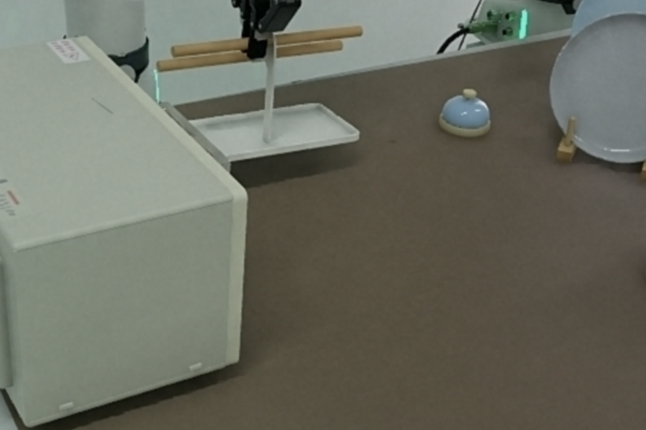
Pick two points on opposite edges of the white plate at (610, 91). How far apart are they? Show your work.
Physical size ≈ 18.5 cm
Edges: (628, 11), (628, 162)
Size in the image = 162 − 11 = 151 px
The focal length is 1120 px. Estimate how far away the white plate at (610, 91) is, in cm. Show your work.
Depth = focal length × physical size ÷ size in the image = 1120 × 18.5 ÷ 151 = 137.2 cm
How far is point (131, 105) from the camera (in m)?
1.043
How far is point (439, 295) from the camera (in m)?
1.157
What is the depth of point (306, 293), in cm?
114.7
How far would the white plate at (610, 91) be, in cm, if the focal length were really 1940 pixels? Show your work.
Depth = focal length × physical size ÷ size in the image = 1940 × 18.5 ÷ 151 = 237.7 cm
